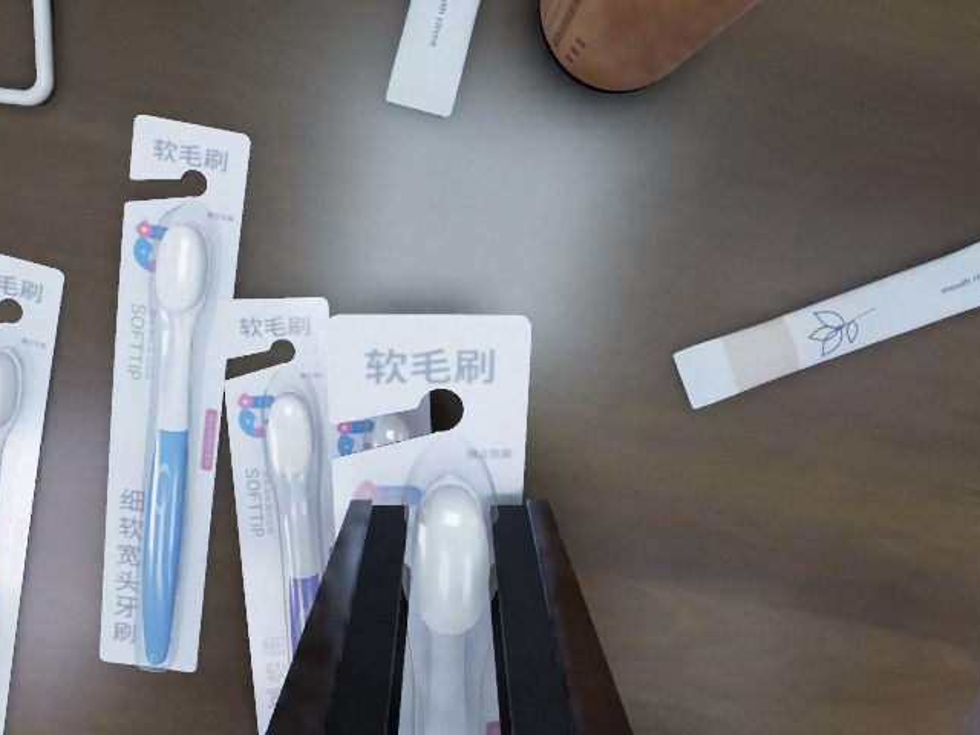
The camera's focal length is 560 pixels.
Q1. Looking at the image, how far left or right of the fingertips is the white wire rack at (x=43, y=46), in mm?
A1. left 139 mm

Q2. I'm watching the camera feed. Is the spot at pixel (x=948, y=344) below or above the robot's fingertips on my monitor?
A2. above

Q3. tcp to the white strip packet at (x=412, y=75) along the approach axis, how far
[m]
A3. 0.130 m

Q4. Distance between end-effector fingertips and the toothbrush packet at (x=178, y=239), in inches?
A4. 5.7 in

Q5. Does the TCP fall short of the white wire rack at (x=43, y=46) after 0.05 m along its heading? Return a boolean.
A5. true

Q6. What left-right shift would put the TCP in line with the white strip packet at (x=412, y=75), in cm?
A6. left 1.3 cm

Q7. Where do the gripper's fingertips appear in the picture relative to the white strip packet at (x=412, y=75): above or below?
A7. below

